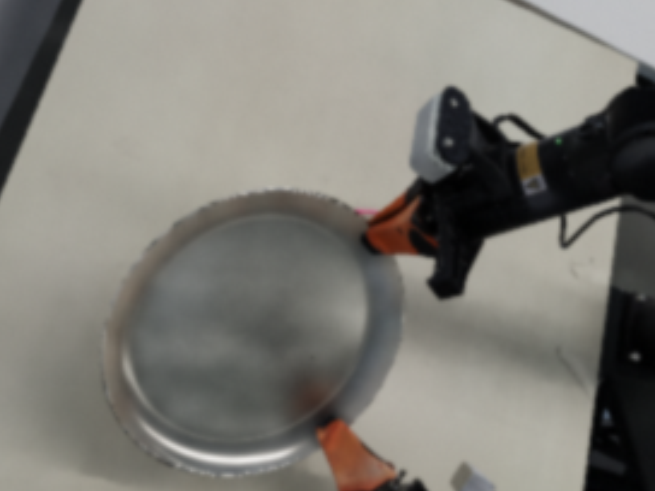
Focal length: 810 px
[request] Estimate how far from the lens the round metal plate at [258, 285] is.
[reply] 66 cm.
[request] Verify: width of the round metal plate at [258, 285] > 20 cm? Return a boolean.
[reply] True
